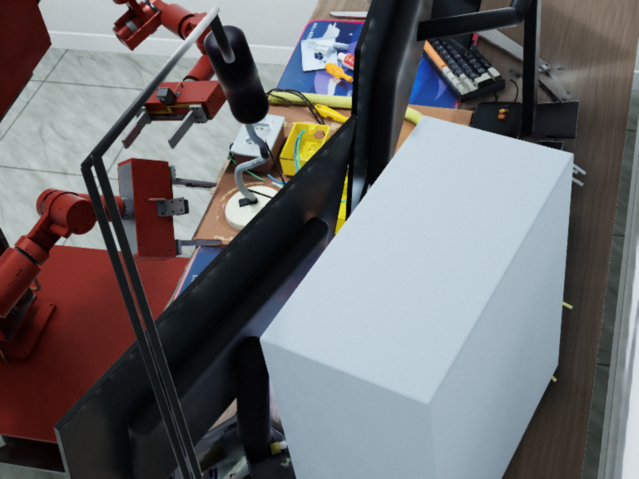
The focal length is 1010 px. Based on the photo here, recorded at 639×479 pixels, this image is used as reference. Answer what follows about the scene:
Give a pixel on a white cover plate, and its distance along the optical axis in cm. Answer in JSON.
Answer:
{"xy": [308, 66], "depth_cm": 222.4}

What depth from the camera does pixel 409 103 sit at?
2.10m

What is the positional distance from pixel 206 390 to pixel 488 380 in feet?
1.20

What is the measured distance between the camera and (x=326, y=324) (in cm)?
112.5

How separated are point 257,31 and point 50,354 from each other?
153.3 centimetres

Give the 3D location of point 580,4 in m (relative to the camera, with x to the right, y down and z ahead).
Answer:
(0.587, -0.529, 2.273)

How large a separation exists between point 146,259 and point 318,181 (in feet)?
1.34

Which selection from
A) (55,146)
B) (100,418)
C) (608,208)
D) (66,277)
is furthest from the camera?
(55,146)

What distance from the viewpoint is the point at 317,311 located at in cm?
114.0

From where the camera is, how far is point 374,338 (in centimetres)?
110.2

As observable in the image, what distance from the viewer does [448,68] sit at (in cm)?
211.0

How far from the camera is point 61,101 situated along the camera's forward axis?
3538 mm

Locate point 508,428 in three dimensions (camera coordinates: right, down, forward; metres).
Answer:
(0.262, 0.262, 1.398)

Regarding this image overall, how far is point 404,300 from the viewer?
1.14m

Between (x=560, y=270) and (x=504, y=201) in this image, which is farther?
(x=560, y=270)

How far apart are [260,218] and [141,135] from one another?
217.8cm

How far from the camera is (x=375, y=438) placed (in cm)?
114.2

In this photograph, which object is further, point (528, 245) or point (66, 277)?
point (66, 277)
